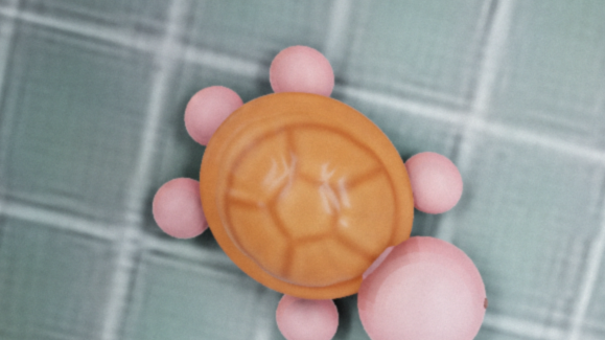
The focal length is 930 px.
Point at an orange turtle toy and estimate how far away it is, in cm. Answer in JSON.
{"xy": [257, 196], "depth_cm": 20.6}
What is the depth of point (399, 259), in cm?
21.4
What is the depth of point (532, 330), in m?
0.238
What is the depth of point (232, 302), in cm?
23.6
